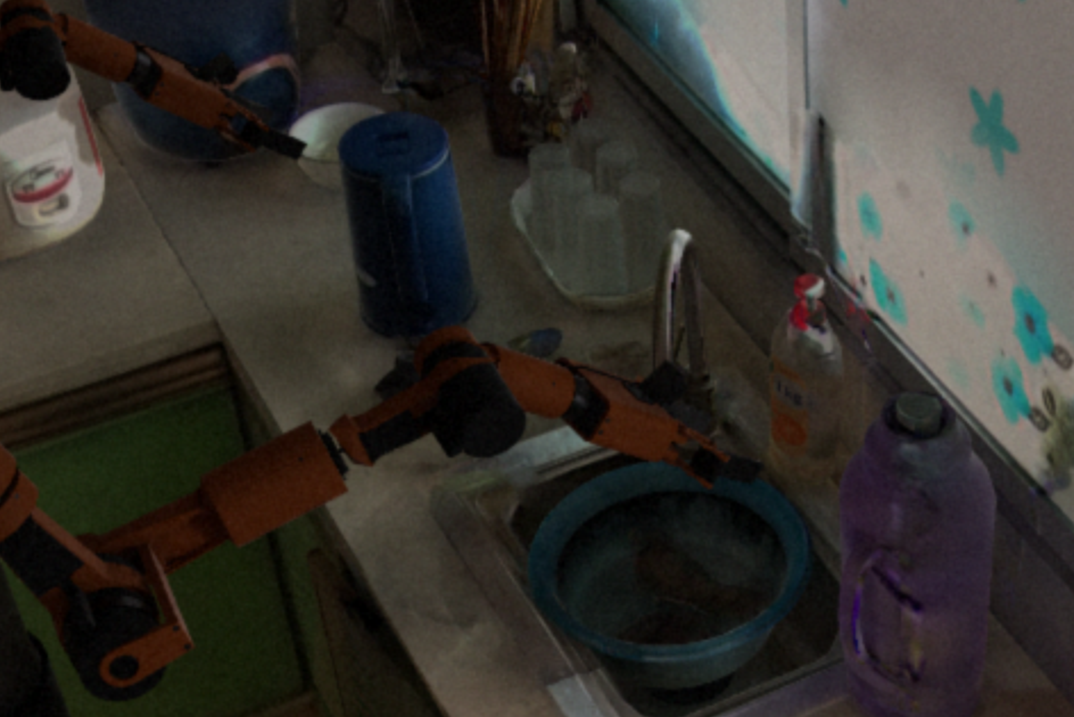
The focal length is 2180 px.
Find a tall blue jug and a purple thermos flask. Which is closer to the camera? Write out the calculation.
Tall blue jug: pixel (403, 287), depth ≈ 265.8 cm
Purple thermos flask: pixel (904, 506), depth ≈ 208.3 cm
Comparison: 208.3 < 265.8
Closer to the camera: purple thermos flask
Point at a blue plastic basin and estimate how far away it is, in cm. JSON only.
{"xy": [576, 526], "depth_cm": 255.3}
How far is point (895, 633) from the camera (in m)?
2.180
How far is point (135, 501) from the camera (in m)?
2.921
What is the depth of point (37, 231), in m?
2.871
